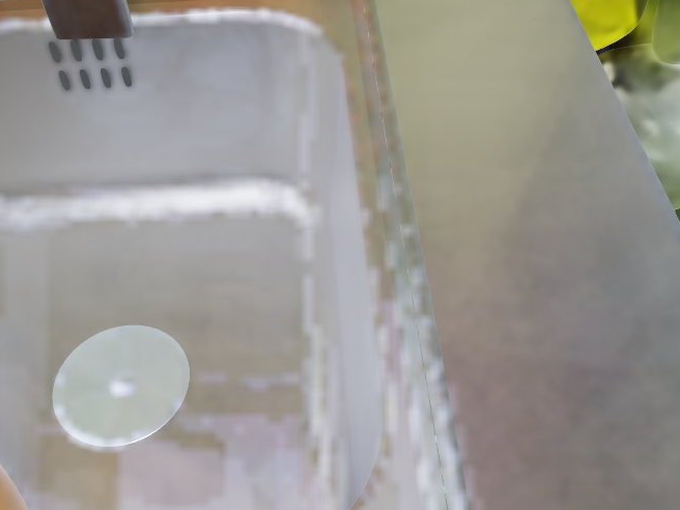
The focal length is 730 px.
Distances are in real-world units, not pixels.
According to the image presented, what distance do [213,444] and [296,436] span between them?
0.168 feet

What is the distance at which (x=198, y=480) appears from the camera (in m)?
0.429

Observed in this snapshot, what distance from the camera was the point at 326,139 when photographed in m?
0.498

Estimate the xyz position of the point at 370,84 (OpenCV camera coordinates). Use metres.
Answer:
(0.017, -0.096, 0.411)

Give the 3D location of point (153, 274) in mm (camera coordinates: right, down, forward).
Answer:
(-135, 14, 525)

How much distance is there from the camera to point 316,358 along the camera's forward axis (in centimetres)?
47.6

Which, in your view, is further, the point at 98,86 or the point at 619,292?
the point at 98,86

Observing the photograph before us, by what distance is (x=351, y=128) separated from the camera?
392mm

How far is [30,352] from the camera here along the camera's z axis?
0.484m

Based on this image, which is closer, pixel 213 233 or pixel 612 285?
pixel 612 285

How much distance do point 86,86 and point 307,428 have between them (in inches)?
10.73

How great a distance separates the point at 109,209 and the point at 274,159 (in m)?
0.134

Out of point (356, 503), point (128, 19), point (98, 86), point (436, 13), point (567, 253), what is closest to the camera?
point (128, 19)

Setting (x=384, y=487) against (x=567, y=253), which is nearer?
(x=384, y=487)

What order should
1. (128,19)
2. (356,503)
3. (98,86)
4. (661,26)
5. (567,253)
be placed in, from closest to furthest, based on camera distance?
(128,19), (356,503), (567,253), (98,86), (661,26)

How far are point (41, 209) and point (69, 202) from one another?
2.2cm

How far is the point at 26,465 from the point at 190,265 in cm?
17.1

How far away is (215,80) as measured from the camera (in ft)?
1.631

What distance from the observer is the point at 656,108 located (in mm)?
960

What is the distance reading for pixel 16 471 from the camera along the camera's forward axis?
0.433m

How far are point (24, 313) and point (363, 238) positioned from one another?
0.284m

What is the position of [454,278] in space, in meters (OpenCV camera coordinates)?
(0.049, 0.010, 0.317)

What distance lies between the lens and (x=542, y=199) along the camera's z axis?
1.134 feet
